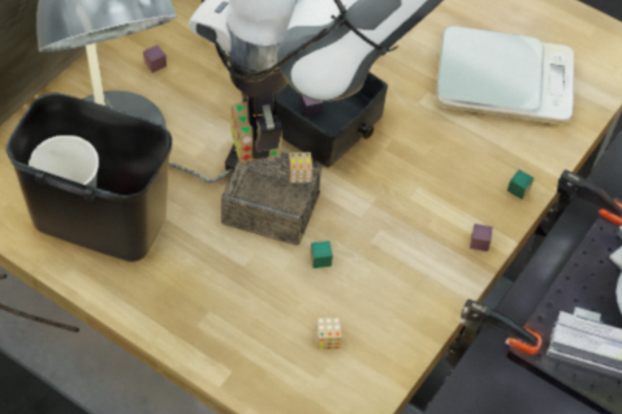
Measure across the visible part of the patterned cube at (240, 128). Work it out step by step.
Actual size ≈ 7.8 cm
Opposite edges: (235, 102), (248, 161)
Apparent size = √((248 - 235)² + (161 - 102)²) = 60 px
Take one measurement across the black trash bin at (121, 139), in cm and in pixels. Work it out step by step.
Actual size ≈ 21.6 cm
Opposite edges: (6, 147), (167, 201)
Apparent size = √((167 - 6)² + (201 - 147)²) = 170 px
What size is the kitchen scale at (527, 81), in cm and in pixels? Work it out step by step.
Actual size ≈ 20.4 cm
Opposite edges: (438, 65), (573, 84)
Apparent size = √((573 - 438)² + (84 - 65)²) = 136 px
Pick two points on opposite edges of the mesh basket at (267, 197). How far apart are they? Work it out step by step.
Actual size ≈ 12.4 cm
Opposite edges: (229, 181), (314, 206)
Apparent size = √((314 - 229)² + (206 - 181)²) = 89 px
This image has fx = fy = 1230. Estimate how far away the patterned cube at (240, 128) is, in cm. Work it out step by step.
Distance = focal length × actual size / apparent size = 1230 × 7.8 / 60 = 159.9 cm
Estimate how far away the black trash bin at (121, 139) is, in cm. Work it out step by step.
Distance = focal length × actual size / apparent size = 1230 × 21.6 / 170 = 156.3 cm
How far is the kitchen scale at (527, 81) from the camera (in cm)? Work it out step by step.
Distance = focal length × actual size / apparent size = 1230 × 20.4 / 136 = 184.5 cm
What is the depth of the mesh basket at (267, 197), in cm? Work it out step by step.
Distance = focal length × actual size / apparent size = 1230 × 12.4 / 89 = 171.4 cm
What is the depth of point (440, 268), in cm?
164.8
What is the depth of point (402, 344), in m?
1.575
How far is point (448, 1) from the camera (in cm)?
195.3
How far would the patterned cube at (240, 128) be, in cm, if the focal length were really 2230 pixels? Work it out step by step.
Distance = focal length × actual size / apparent size = 2230 × 7.8 / 60 = 289.9 cm
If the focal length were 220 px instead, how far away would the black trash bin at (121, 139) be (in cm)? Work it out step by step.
Distance = focal length × actual size / apparent size = 220 × 21.6 / 170 = 28.0 cm
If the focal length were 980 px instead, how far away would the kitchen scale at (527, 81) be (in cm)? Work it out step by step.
Distance = focal length × actual size / apparent size = 980 × 20.4 / 136 = 147.0 cm
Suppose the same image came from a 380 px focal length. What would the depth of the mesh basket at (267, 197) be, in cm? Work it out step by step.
Distance = focal length × actual size / apparent size = 380 × 12.4 / 89 = 52.9 cm
